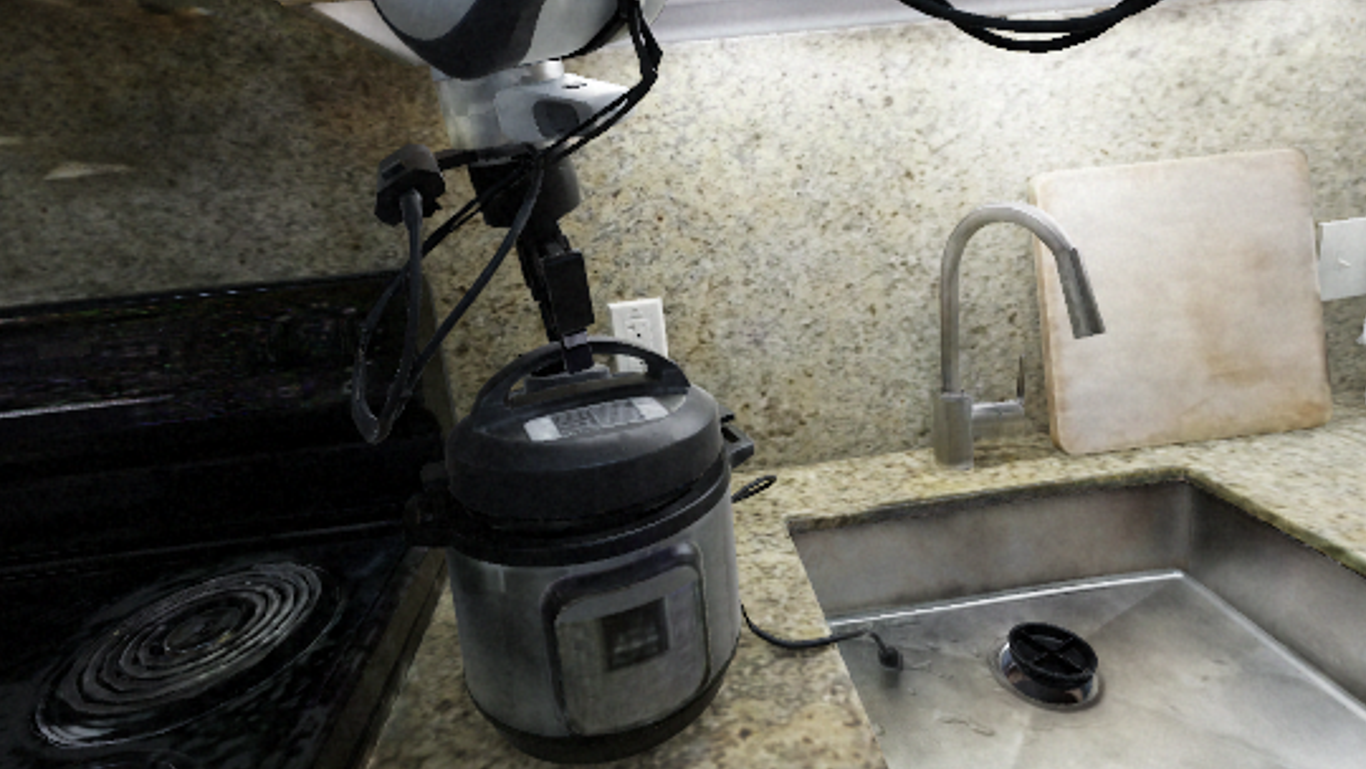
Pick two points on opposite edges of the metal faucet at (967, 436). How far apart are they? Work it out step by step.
Physical size: about 10.5 cm
Endpoints: (967, 392), (967, 469)
Size in pixels = 469 - 392 = 77 px
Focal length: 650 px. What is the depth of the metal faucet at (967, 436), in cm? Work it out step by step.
Distance = focal length * physical size / size in pixels = 650 * 10.5 / 77 = 88.6 cm
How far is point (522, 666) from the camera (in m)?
0.451
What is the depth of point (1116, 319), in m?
0.854
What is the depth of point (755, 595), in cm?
65.2
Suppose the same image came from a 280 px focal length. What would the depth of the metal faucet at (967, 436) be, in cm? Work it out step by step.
Distance = focal length * physical size / size in pixels = 280 * 10.5 / 77 = 38.2 cm
